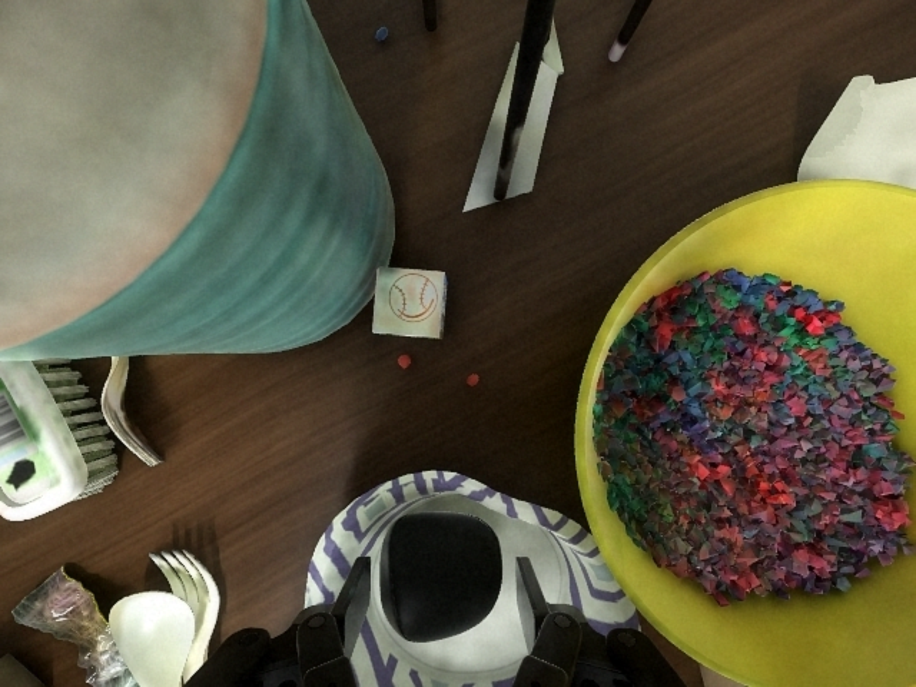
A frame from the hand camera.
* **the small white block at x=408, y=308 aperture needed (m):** 0.031
